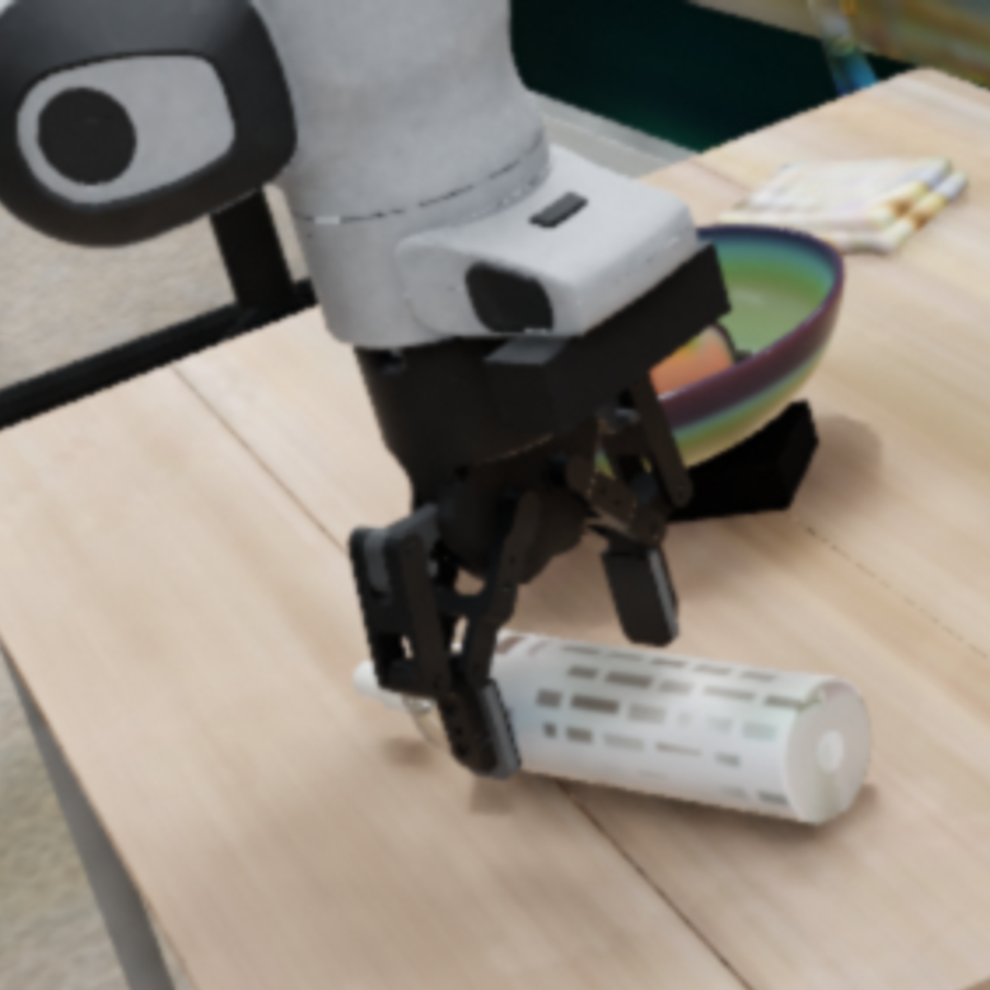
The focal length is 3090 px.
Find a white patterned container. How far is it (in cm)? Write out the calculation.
Position in the image: (729, 722)
Opposite edges: (668, 797), (688, 657)
Size in pixels = √((688 - 668)² + (797 - 657)²) = 141 px
Physical size ≈ 4.8 cm
Depth = focal length · physical size / size in pixels = 3090 · 4.8 / 141 = 105.2 cm
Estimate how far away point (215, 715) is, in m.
1.25
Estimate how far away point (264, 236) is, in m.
2.68
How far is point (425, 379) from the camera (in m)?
1.01
